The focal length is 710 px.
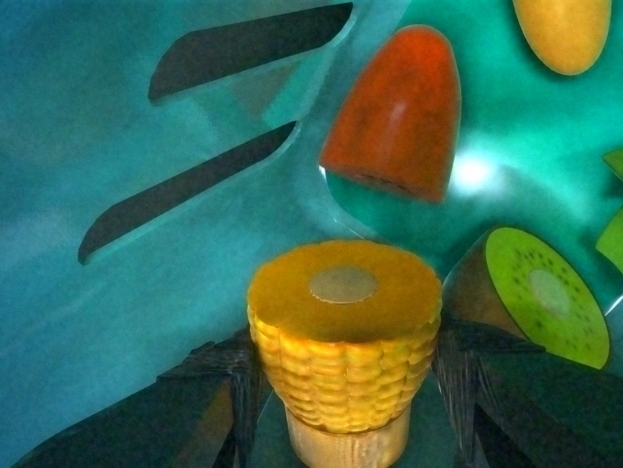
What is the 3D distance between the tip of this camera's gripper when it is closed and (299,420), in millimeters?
21

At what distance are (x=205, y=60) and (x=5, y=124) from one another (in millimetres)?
120

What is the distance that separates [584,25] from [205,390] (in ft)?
0.356

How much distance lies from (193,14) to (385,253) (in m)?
0.065

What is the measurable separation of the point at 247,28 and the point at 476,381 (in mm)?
119

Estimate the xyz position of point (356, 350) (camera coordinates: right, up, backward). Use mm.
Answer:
(8, -20, -123)

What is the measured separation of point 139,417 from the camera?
9.8 cm

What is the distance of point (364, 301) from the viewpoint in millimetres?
133

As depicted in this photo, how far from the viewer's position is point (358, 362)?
4.87 inches

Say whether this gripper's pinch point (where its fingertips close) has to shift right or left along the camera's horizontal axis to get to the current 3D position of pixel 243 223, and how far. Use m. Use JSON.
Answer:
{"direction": "left", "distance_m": 0.025}

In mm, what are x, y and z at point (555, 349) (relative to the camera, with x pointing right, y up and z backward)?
(58, -27, -167)

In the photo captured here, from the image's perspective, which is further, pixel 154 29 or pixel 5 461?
pixel 5 461

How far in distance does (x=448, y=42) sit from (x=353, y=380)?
0.086m

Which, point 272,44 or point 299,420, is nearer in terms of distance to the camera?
point 299,420

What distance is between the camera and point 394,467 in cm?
16.8

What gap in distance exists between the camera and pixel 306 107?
185mm

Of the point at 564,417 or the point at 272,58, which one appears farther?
the point at 272,58

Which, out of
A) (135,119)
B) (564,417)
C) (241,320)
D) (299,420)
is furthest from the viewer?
(241,320)

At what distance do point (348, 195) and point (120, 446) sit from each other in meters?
0.129

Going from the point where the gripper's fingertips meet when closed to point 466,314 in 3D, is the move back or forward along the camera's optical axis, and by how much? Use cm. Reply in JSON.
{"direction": "forward", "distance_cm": 2.3}

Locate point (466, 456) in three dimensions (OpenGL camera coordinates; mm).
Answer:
(28, -40, -126)

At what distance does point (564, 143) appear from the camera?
0.182 meters

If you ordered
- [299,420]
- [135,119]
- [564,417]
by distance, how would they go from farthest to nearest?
1. [299,420]
2. [135,119]
3. [564,417]

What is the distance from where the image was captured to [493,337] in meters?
0.126

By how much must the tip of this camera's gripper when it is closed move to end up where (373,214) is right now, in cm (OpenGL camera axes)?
(1.1, 2.7, -5.7)

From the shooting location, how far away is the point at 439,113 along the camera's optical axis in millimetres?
164

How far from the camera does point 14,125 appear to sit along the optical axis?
89 mm
